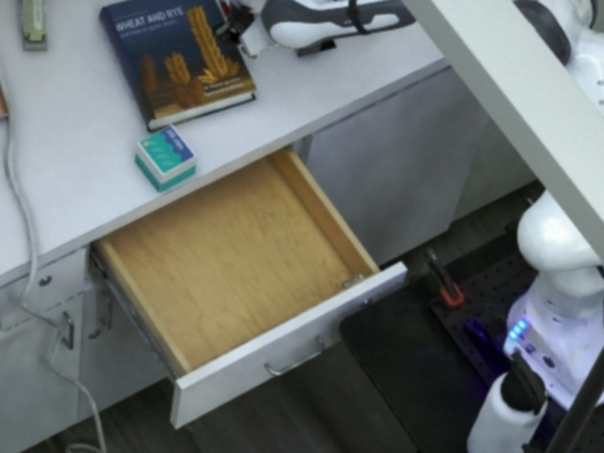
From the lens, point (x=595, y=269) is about 10.5ft away.
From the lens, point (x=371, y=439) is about 13.8ft away.
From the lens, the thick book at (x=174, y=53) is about 11.5ft away.
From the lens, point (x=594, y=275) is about 10.5ft away.
